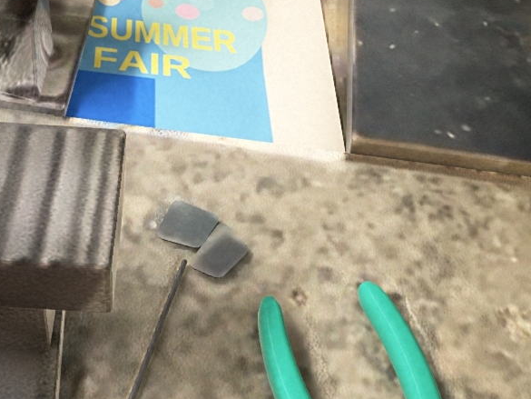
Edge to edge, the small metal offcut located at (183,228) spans two centimetres.
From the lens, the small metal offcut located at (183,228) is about thirty-five centimetres away.
